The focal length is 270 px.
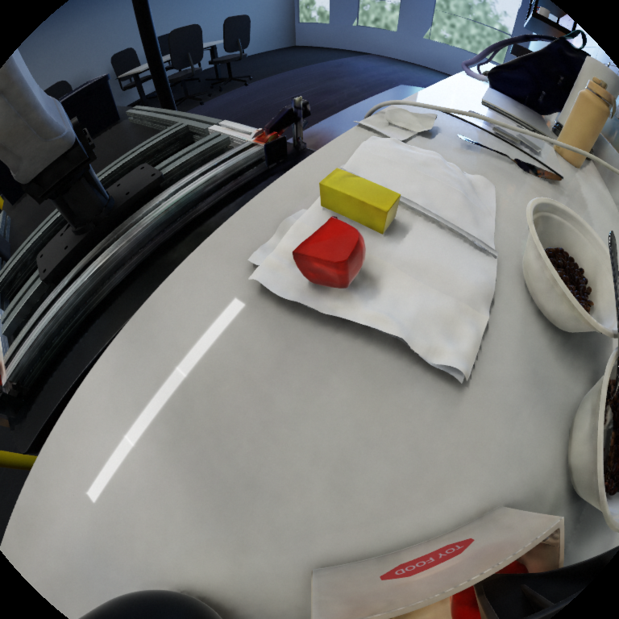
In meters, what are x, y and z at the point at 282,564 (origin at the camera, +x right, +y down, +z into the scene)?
(-0.016, 0.152, 0.110)

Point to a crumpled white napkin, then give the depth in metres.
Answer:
(398, 125), 0.326 metres

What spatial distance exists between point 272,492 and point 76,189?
1.081 ft

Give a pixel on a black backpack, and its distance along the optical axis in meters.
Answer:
(521, 91), 0.504 meters

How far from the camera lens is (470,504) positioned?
0.122 metres

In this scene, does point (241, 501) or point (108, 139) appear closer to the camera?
point (241, 501)

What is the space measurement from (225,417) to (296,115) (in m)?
0.387

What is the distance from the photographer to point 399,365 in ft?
0.556

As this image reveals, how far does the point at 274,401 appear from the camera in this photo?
0.160m

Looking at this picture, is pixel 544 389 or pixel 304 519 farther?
pixel 544 389

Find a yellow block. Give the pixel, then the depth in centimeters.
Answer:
(345, 193), 20.0 centimeters

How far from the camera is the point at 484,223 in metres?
0.232

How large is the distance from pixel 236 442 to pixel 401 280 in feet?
0.530

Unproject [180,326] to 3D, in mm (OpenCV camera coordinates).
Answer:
(-95, 13, 184)

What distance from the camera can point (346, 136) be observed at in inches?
12.21

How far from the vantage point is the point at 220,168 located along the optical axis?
11.20 inches

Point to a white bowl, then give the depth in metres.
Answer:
[581,431], 0.112 metres

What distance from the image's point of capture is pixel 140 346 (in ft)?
0.577

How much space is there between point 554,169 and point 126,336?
71.1cm

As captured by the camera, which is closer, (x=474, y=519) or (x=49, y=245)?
(x=474, y=519)

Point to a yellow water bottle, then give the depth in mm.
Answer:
(561, 136), 354 mm

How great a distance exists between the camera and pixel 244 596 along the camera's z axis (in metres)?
0.096
